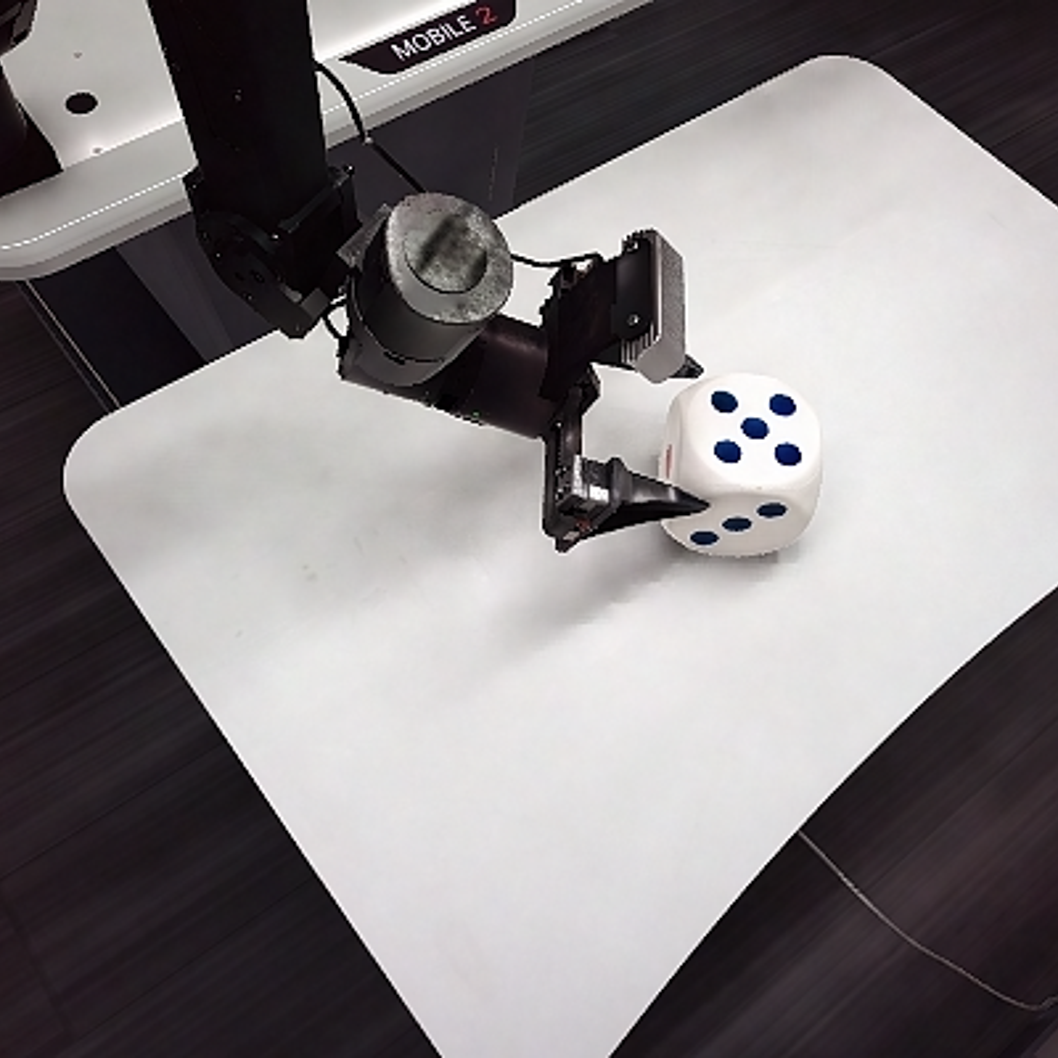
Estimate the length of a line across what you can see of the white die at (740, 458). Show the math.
Actual span ~ 10.7 cm
Opposite edges: (740, 373), (740, 554)
Apparent span = 554 - 373 = 181 px
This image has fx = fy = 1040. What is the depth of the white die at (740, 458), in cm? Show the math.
Depth = focal length * actual span / apparent span = 1040 * 10.7 / 181 = 61.5 cm
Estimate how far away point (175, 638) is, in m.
0.571
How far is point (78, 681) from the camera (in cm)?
122.5
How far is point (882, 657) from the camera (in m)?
0.608
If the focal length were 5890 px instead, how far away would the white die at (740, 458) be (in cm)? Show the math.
Depth = focal length * actual span / apparent span = 5890 * 10.7 / 181 = 348.2 cm
